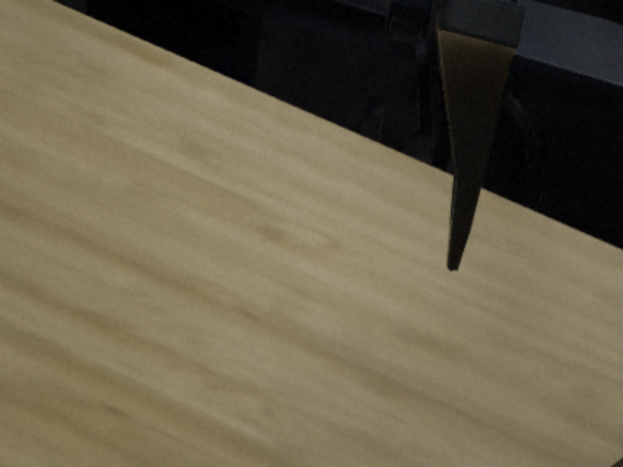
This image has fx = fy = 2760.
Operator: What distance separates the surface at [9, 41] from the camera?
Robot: roughly 102.3 centimetres
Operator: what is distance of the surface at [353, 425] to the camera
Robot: roughly 91.7 centimetres
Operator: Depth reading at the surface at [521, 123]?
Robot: roughly 127.1 centimetres
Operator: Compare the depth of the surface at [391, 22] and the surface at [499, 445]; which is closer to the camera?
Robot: the surface at [499, 445]
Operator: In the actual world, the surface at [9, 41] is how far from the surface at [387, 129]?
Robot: roughly 106.6 centimetres
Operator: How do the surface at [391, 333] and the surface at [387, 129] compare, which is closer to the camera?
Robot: the surface at [391, 333]
